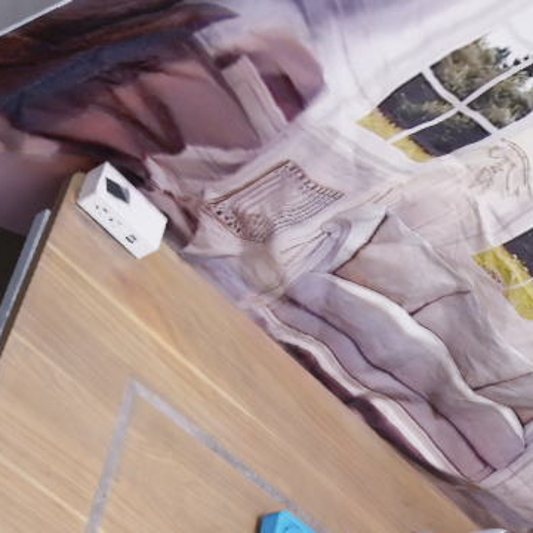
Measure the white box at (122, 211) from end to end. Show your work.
Actual size ≈ 15.2 cm
Opposite edges: (86, 177), (158, 246)
Apparent size = √((158 - 86)² + (246 - 177)²) = 100 px
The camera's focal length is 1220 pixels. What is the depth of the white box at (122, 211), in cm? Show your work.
Depth = focal length · actual size / apparent size = 1220 · 15.2 / 100 = 185.4 cm
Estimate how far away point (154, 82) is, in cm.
174.1
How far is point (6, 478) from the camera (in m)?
1.541
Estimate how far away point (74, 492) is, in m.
1.621
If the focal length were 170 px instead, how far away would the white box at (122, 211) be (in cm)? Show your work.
Depth = focal length · actual size / apparent size = 170 · 15.2 / 100 = 25.8 cm
